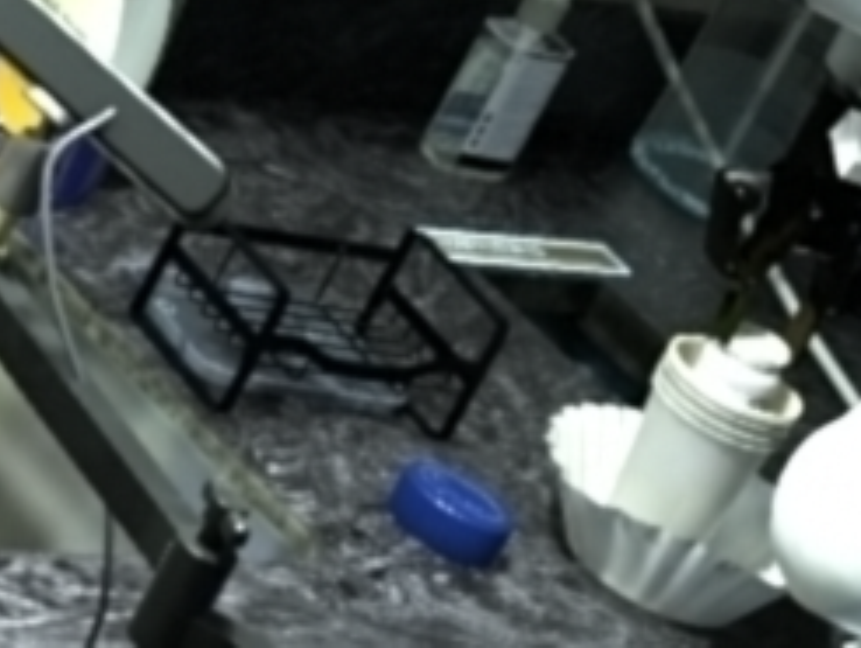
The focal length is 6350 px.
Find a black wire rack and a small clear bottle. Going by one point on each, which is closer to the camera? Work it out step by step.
Black wire rack: at (243, 355), depth ≈ 368.6 cm
Small clear bottle: at (495, 131), depth ≈ 419.9 cm
Compare the depths: 368.6 < 419.9
Answer: black wire rack
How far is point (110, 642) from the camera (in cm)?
336.4
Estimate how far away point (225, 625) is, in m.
2.676
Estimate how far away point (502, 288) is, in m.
4.106
